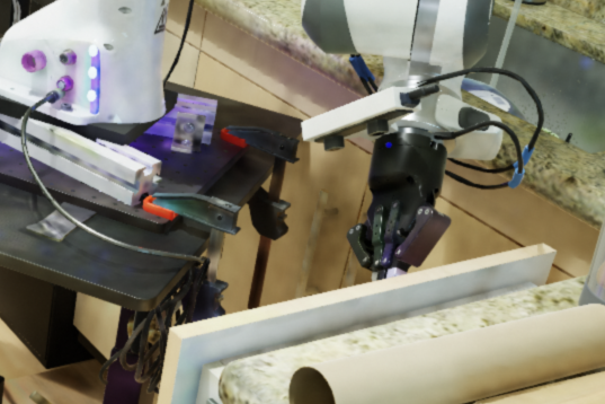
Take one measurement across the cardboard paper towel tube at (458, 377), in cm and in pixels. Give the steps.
Real size ≈ 4.7 cm
Edges: (449, 335), (464, 402)
Size in pixels = √((464 - 449)² + (402 - 335)²) = 69 px
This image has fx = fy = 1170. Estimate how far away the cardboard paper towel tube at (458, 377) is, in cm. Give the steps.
Depth = focal length · real size / size in pixels = 1170 · 4.7 / 69 = 79.7 cm
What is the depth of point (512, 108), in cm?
171.7
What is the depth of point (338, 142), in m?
1.173
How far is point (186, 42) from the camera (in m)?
1.810
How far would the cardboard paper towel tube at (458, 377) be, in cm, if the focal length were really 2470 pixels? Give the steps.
Depth = focal length · real size / size in pixels = 2470 · 4.7 / 69 = 168.2 cm
